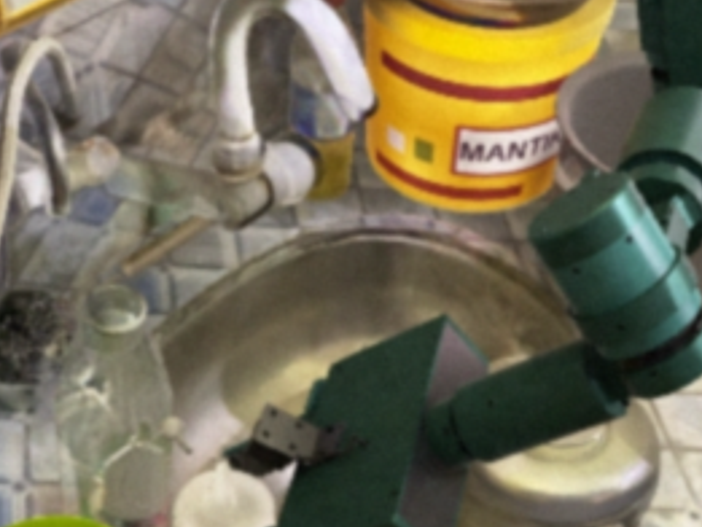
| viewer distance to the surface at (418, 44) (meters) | 1.22 |
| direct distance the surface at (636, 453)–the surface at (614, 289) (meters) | 0.28 |
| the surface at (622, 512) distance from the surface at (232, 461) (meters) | 0.24 |
